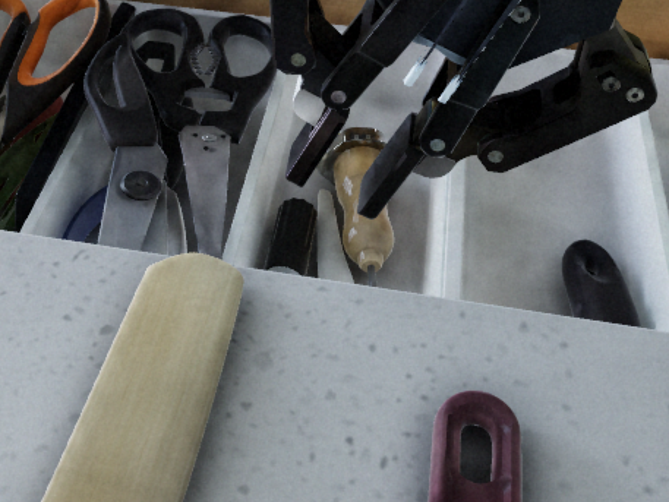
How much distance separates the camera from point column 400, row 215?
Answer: Looks like 0.539 m.
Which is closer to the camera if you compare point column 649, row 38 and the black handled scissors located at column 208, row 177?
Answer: It looks like the black handled scissors located at column 208, row 177 is nearer.
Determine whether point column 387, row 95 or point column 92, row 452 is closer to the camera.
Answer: Closer: point column 92, row 452
